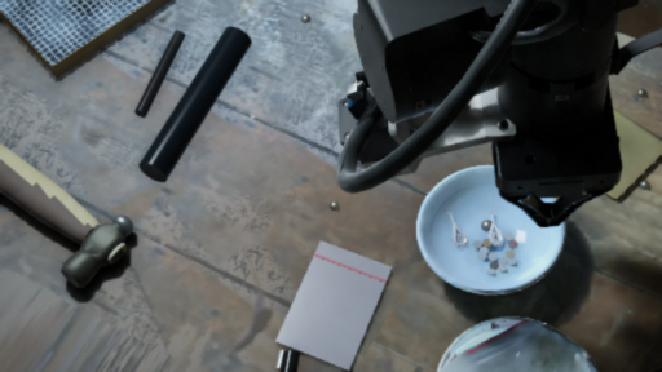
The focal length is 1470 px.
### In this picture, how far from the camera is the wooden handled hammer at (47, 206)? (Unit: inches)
Around 37.3 inches

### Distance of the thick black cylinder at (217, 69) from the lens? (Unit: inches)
Around 39.1 inches

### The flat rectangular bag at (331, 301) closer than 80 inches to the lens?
Yes

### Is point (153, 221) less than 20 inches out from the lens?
No

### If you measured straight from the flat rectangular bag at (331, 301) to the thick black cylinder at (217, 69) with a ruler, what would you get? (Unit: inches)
Around 7.3 inches

